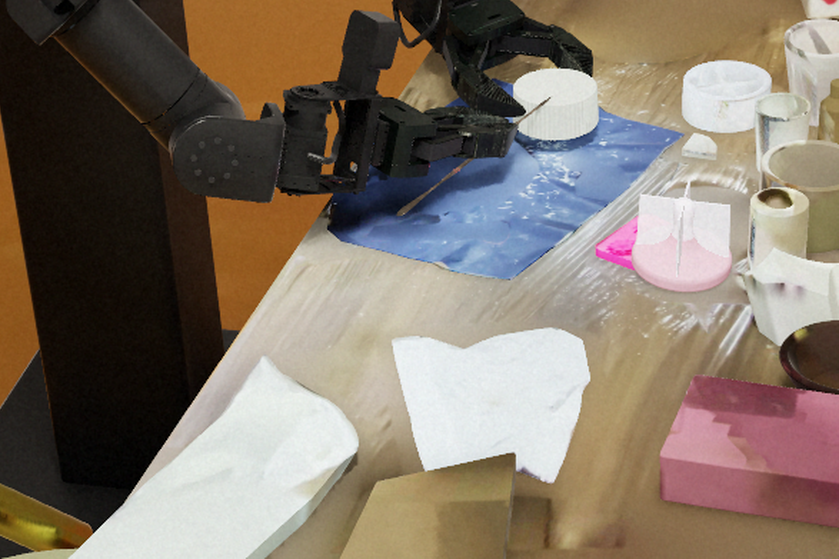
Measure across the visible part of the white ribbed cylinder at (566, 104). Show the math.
True size ≈ 7.9 cm
Endpoints: (521, 104), (597, 104)
Size in pixels = 597 - 521 = 76 px
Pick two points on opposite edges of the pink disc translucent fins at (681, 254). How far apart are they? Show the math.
True size ≈ 8.7 cm
Endpoints: (681, 197), (681, 291)
Size in pixels = 291 - 197 = 94 px
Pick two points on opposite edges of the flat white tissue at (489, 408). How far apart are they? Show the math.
True size ≈ 14.7 cm
Endpoints: (408, 414), (580, 403)
Size in pixels = √((580 - 408)² + (414 - 403)²) = 172 px
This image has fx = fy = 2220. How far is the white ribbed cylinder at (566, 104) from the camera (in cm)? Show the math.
Distance from the camera = focal length × true size / size in pixels = 2220 × 7.9 / 76 = 230.8 cm
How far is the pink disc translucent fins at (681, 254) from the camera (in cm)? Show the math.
Distance from the camera = focal length × true size / size in pixels = 2220 × 8.7 / 94 = 205.5 cm
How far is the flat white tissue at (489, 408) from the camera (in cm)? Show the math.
Distance from the camera = focal length × true size / size in pixels = 2220 × 14.7 / 172 = 189.7 cm
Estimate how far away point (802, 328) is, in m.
1.898
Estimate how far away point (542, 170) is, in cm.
225.8
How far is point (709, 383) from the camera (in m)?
1.838
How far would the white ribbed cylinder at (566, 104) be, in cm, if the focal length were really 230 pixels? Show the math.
Distance from the camera = focal length × true size / size in pixels = 230 × 7.9 / 76 = 23.9 cm
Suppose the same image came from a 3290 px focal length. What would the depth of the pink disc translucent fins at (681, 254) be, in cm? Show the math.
Distance from the camera = focal length × true size / size in pixels = 3290 × 8.7 / 94 = 304.5 cm
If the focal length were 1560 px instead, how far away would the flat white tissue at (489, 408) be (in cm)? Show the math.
Distance from the camera = focal length × true size / size in pixels = 1560 × 14.7 / 172 = 133.3 cm
